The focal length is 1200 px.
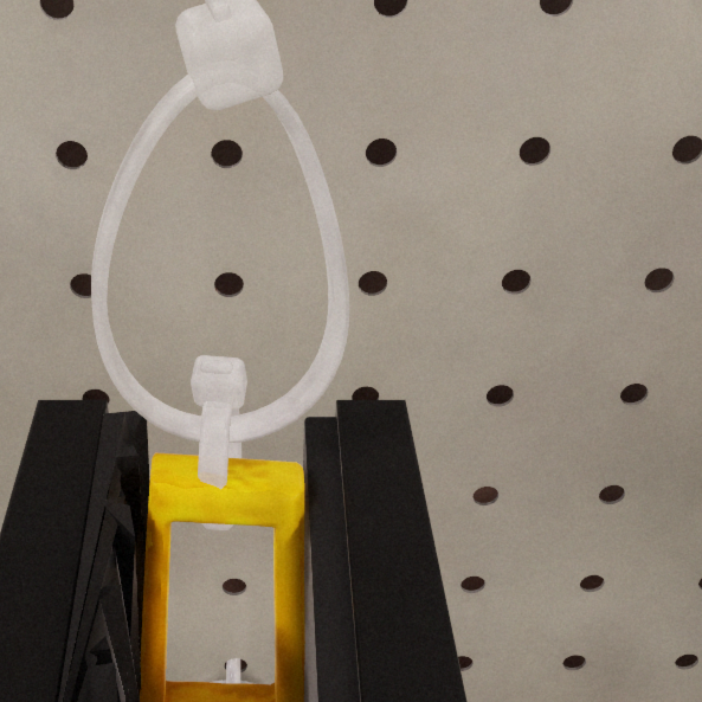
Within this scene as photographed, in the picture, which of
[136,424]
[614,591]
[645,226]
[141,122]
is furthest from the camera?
[614,591]

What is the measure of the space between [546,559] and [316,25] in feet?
0.475

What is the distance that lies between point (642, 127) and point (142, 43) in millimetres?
93

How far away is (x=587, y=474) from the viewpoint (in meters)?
0.278

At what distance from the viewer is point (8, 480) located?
0.266m

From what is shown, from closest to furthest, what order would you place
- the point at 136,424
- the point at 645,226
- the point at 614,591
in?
the point at 136,424
the point at 645,226
the point at 614,591

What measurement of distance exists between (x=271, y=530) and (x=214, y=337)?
0.057 meters

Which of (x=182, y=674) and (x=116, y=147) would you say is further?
(x=182, y=674)

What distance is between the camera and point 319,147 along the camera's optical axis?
0.737ft

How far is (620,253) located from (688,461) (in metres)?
0.060

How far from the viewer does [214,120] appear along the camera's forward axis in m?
0.220

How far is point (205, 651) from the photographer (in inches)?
11.98

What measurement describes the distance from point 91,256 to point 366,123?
0.060 m

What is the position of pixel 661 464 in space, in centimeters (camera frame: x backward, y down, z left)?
(-27.8, 2.6, -7.0)

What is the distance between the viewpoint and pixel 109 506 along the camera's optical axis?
0.100m

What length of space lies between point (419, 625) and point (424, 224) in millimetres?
152

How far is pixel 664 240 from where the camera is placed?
243 mm

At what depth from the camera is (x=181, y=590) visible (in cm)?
29.1

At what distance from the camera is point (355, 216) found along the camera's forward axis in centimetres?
23.4

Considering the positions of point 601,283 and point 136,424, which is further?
point 601,283

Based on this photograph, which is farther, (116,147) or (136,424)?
(116,147)

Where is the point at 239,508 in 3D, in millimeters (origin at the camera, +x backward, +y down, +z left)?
(-101, 13, 9)

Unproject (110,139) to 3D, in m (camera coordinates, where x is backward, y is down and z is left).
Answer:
(-0.220, -0.039, 0.045)
